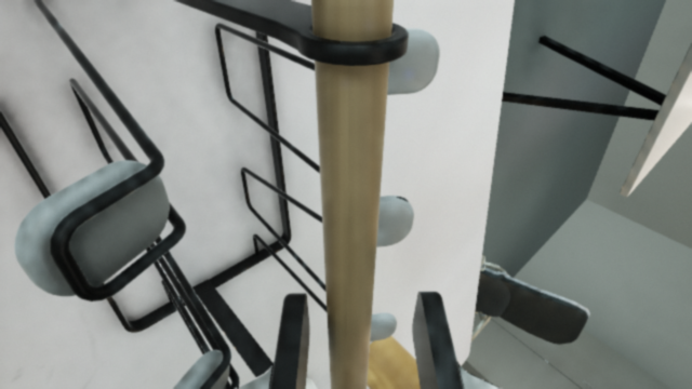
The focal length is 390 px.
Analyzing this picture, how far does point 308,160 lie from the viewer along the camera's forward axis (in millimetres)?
195

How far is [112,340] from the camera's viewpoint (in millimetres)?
284

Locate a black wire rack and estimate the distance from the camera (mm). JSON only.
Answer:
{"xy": [332, 32], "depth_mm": 59}

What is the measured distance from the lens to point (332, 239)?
8.8 cm

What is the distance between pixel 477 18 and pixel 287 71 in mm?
222

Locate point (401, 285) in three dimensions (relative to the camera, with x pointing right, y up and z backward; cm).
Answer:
(8.3, -13.6, -57.5)

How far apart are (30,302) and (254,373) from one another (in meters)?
0.141

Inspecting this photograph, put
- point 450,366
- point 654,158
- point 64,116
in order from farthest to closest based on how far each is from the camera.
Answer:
point 654,158, point 64,116, point 450,366

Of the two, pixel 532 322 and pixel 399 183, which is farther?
pixel 532 322

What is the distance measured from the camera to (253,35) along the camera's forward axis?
0.241 metres

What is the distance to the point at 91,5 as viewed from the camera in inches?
7.21

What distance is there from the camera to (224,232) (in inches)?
11.95

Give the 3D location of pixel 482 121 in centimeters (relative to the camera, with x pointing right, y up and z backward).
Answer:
(17.4, 9.3, -49.2)

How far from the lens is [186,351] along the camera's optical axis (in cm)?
34.1

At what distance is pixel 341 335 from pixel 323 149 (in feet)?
0.198

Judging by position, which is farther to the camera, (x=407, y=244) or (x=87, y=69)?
(x=407, y=244)

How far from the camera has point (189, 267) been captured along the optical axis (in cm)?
29.8

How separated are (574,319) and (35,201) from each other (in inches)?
59.91
